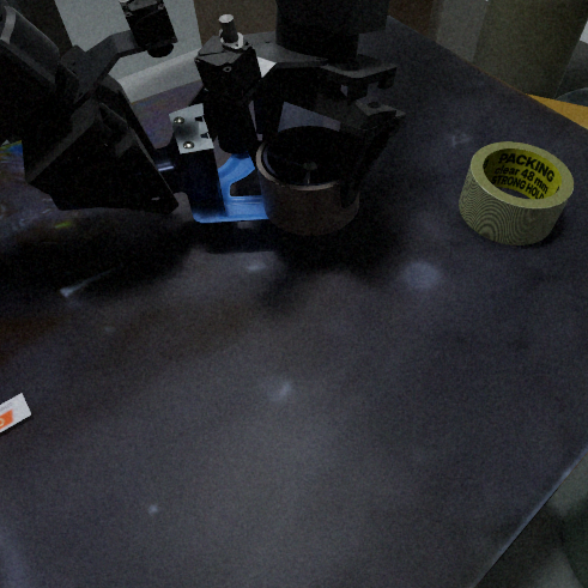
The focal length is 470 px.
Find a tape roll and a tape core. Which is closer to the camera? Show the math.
Tape roll: pixel (502, 164), depth: about 49.4 cm
Tape core: pixel (331, 217), depth: about 38.8 cm
Compare the depths: 38.8 < 49.4
Closer: tape core
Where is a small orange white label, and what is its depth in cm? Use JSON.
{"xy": [1, 419], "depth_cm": 33.2}
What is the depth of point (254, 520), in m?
0.31
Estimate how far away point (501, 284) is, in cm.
44.1
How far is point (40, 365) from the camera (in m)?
0.36
